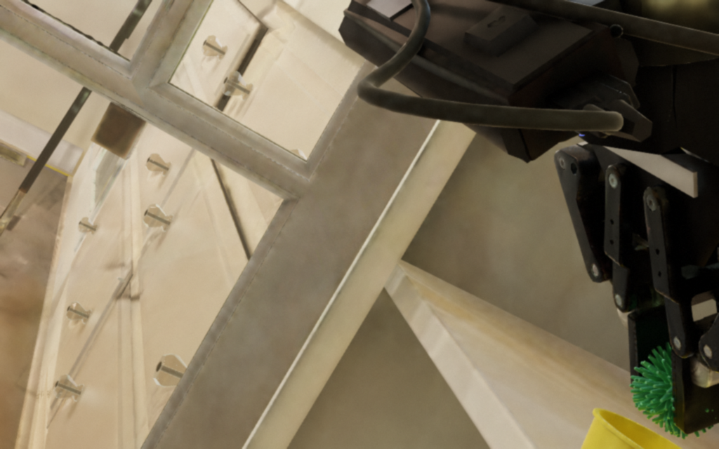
Query: Checking: how far is the green spiky ball seen at (656, 377) from my camera right now?
A: 19.4 centimetres B: 40.4 centimetres C: 28.0 centimetres D: 13.4 centimetres
Result: B
Query: Between pixel (459, 14) and the green spiky ball seen at (656, 377), what's the distance?
A: 18.5 centimetres B: 166.7 centimetres C: 38.5 centimetres D: 80.1 centimetres
Result: A
Query: What's the range from the camera to pixel (345, 430)?
A: 37.2 centimetres B: 74.5 centimetres C: 18.5 centimetres D: 149.6 centimetres
Result: B
Query: Give me the range from the camera to pixel (524, 296).
A: 74.4 centimetres B: 21.6 centimetres C: 32.6 centimetres D: 49.3 centimetres
Result: A
Query: Find the real distance, not the image one, between pixel (184, 389) and pixel (524, 296).
A: 37.6 centimetres B: 54.8 centimetres C: 17.7 centimetres D: 25.8 centimetres
Result: D
Query: Say the depth of pixel (582, 182).
A: 215.1 centimetres B: 71.5 centimetres C: 124.0 centimetres D: 41.2 centimetres
Result: D
Query: So how far away from us is pixel (459, 14) in this picture?
A: 17.5 centimetres B: 30.2 centimetres
Result: B
